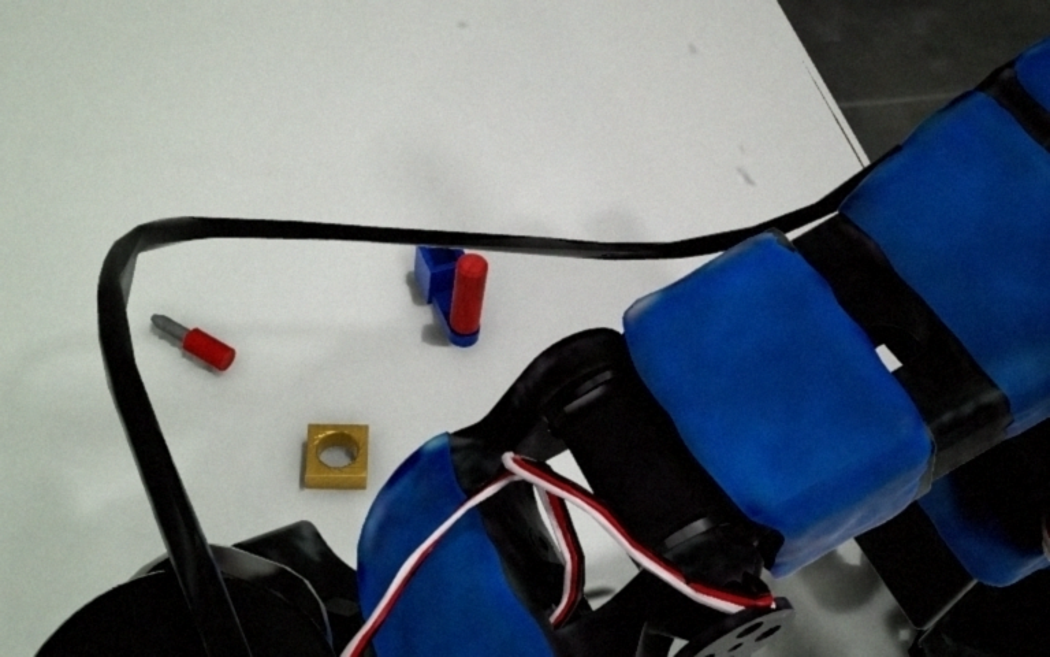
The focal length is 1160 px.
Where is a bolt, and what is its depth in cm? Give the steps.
Pixel: (208, 355)
Endpoints: (150, 316), (232, 362)
Apparent size = √((232 − 150)² + (362 − 316)²) = 94 px
Actual size ≈ 3.7 cm
Distance from the camera = focal length × actual size / apparent size = 1160 × 3.7 / 94 = 45.7 cm
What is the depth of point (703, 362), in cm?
20.6
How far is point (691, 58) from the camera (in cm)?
59.4
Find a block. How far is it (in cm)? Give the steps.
Pixel: (352, 478)
Endpoints: (336, 489), (337, 424)
Apparent size = √((337 − 336)² + (489 − 424)²) = 65 px
Actual size ≈ 2.4 cm
Distance from the camera = focal length × actual size / apparent size = 1160 × 2.4 / 65 = 42.8 cm
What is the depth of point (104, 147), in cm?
50.7
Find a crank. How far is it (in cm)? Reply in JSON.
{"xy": [454, 293], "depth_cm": 44.4}
